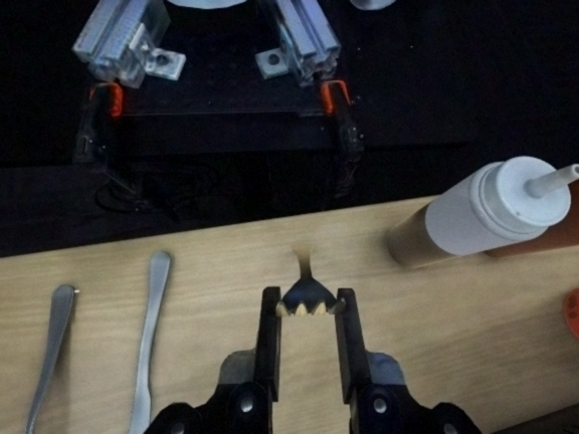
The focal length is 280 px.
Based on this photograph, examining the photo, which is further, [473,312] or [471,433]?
[473,312]

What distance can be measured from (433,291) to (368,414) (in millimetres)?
229

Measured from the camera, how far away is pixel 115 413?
0.238 meters

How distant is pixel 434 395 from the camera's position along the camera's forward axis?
244 millimetres

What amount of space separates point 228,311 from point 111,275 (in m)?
0.118

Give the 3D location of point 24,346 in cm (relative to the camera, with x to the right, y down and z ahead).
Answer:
(-23.3, 11.5, 25.2)

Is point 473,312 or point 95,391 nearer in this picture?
point 95,391

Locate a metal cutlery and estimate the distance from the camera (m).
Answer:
(161,279), 0.265 m

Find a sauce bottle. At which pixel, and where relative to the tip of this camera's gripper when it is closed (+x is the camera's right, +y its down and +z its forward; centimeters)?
(467, 222), offset (9.6, -3.3, 3.5)

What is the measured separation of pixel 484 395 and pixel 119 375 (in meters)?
0.327

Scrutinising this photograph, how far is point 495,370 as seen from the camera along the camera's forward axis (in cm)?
25.0

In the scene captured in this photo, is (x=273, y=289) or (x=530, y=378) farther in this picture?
(x=530, y=378)

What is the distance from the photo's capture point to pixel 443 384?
247 mm

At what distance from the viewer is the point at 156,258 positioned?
27.1 cm

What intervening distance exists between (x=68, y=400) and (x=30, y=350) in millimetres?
57

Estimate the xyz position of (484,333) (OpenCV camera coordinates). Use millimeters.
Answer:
(189, 113, 260)

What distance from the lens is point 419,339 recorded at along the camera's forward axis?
0.845ft

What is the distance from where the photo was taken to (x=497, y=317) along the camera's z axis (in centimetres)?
26.4

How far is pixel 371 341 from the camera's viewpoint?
0.257m
